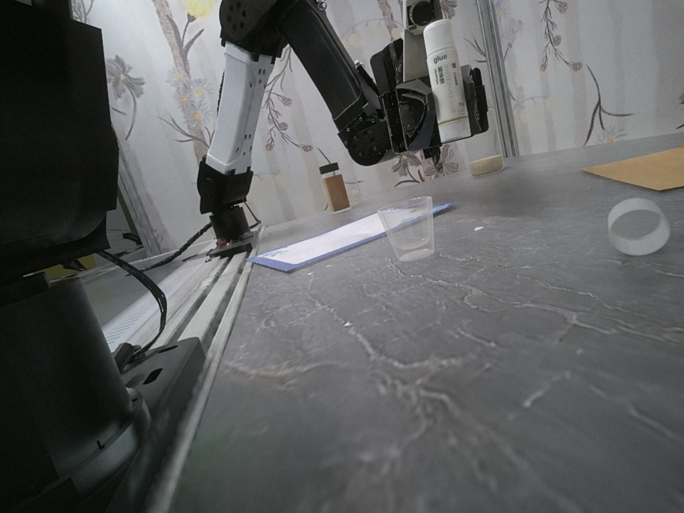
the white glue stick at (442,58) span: 9.3 centimetres.
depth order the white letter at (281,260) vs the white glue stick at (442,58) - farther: The white letter.
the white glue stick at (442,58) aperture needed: 2.4 centimetres.
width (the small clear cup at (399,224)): 3.7 centimetres.
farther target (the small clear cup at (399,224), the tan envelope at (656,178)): The tan envelope.
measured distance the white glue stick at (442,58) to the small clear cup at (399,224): 13.9 centimetres.
